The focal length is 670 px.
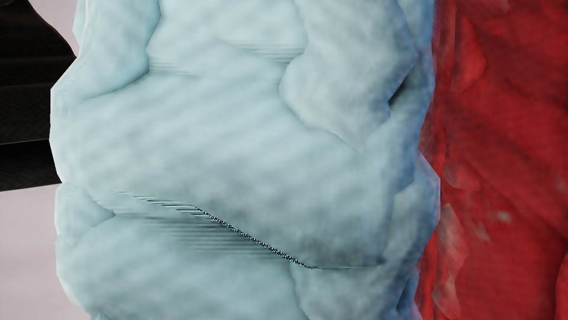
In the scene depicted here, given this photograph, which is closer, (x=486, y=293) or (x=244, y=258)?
(x=244, y=258)

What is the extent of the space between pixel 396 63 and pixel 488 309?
147 mm

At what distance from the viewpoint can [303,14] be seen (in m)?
0.069

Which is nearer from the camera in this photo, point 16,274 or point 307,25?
point 307,25

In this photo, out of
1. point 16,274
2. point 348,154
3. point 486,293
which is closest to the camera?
point 348,154

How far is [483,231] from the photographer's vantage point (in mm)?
194

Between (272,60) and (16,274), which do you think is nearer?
(272,60)

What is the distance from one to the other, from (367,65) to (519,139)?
0.117 meters

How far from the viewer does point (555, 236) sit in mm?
165

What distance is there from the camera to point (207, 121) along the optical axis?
0.072 meters

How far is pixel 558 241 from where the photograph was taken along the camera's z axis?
163 millimetres

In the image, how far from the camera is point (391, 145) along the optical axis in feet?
0.224

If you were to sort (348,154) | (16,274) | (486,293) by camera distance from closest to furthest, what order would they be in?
1. (348,154)
2. (486,293)
3. (16,274)

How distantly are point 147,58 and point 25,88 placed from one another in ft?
0.848

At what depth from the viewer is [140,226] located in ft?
0.271

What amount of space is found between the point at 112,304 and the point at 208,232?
15 mm

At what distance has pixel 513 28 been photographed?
0.179 m

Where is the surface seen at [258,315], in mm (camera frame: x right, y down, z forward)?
(-3, 17, 74)

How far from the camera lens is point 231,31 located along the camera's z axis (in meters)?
0.074

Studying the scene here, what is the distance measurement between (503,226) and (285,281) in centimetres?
12.5

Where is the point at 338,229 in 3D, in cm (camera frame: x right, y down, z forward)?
(0.6, 0.7, 6.8)

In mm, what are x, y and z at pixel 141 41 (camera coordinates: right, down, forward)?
(-17, -14, 78)
